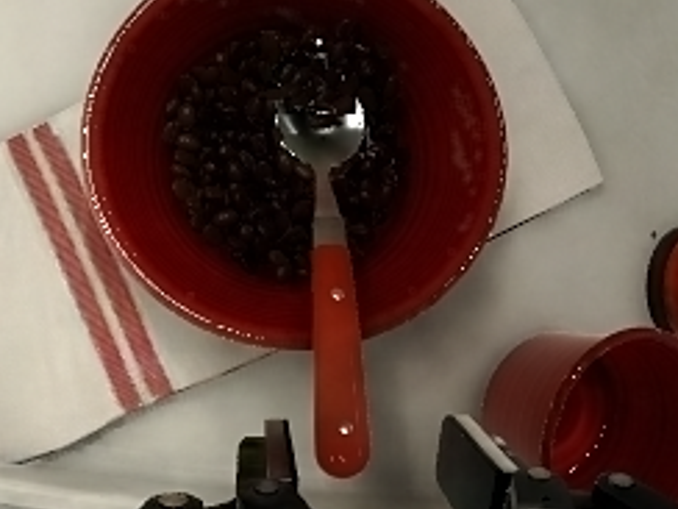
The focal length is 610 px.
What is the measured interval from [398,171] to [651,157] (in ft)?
0.528

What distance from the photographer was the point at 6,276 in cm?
24.1

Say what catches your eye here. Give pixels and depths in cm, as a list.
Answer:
- red handled spoon [332, 440]: 18.7 cm

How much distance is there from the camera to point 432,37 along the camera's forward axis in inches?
9.60

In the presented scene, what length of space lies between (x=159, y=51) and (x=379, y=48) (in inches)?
3.66

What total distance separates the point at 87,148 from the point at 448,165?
148 millimetres

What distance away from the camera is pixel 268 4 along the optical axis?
0.251 m

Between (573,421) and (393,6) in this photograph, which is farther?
(573,421)

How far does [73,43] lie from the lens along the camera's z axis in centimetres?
27.0

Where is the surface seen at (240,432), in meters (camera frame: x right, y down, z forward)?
(-0.045, 0.082, 0.269)

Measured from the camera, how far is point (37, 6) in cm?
26.9

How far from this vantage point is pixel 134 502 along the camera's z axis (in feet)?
0.771

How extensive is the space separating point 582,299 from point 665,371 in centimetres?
6.6

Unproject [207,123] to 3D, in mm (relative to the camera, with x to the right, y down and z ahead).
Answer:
(-58, -60, 267)

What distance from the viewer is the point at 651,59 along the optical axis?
32.0 cm

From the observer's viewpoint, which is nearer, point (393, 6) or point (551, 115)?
point (393, 6)

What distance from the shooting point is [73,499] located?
22.9 centimetres

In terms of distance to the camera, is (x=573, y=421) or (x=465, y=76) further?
(x=573, y=421)
